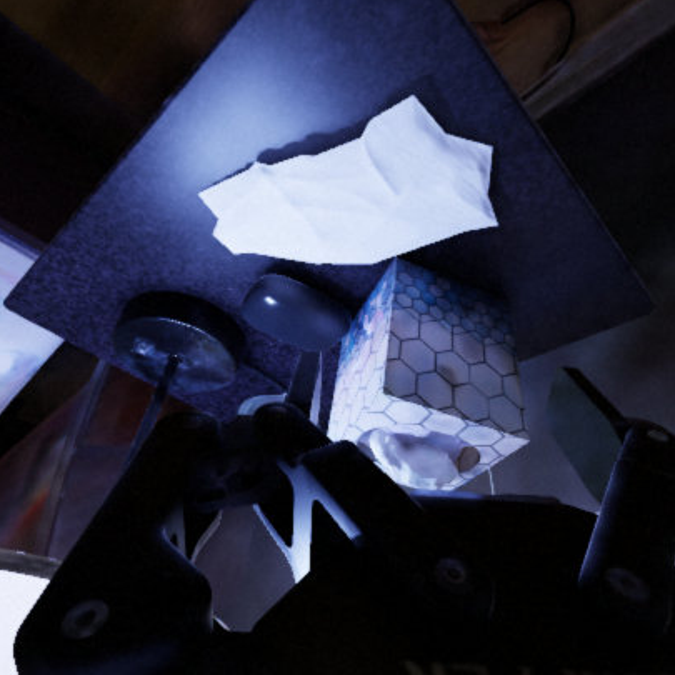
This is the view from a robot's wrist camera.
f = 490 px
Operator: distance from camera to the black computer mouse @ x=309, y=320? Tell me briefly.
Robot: It's about 40.6 centimeters away.
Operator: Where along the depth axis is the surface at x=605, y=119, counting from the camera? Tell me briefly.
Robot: The camera is 71.0 centimeters from the surface at x=605, y=119.
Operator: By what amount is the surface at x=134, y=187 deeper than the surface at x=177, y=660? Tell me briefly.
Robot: By about 29.2 centimeters.
